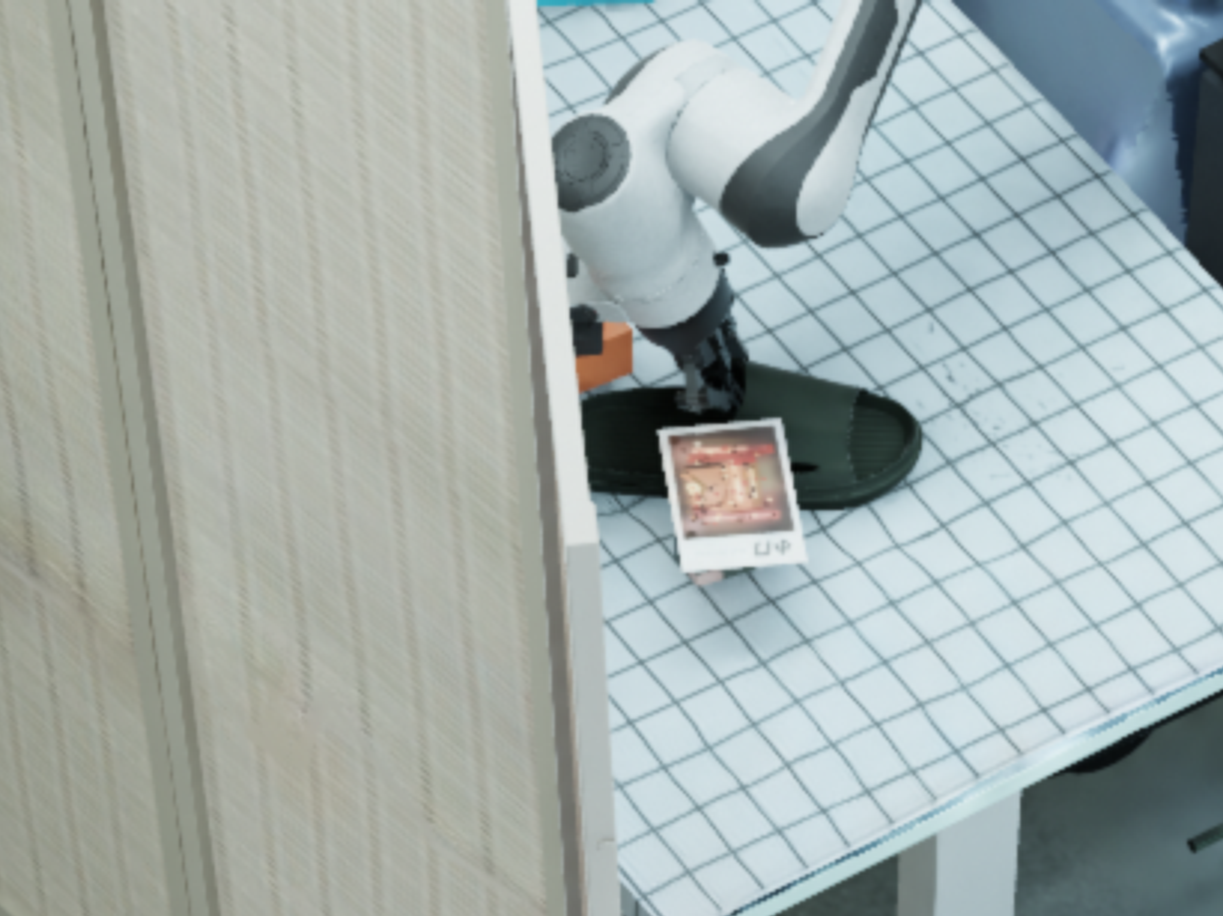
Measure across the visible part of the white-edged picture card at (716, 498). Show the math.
True size ≈ 9.0 cm
Opposite edges: (671, 507), (793, 485)
Apparent size = √((793 − 671)² + (507 − 485)²) = 124 px
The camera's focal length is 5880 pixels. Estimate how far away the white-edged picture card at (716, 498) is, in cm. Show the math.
Depth = focal length × true size / apparent size = 5880 × 9.0 / 124 = 426.8 cm
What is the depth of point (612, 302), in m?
4.196
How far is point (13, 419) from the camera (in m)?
4.383
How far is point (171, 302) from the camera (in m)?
4.049
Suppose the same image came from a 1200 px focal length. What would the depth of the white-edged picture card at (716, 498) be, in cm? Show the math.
Depth = focal length × true size / apparent size = 1200 × 9.0 / 124 = 87.1 cm
